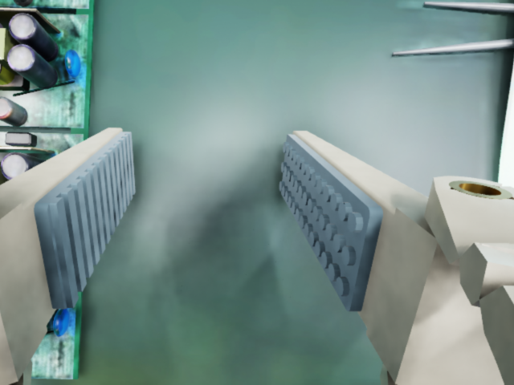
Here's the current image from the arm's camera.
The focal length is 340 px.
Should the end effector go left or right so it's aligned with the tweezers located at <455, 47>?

Right.

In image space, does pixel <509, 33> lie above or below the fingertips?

Above.

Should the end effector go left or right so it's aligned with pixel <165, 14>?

Left.

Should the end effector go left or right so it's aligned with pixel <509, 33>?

Right.

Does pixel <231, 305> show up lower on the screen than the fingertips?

Yes.

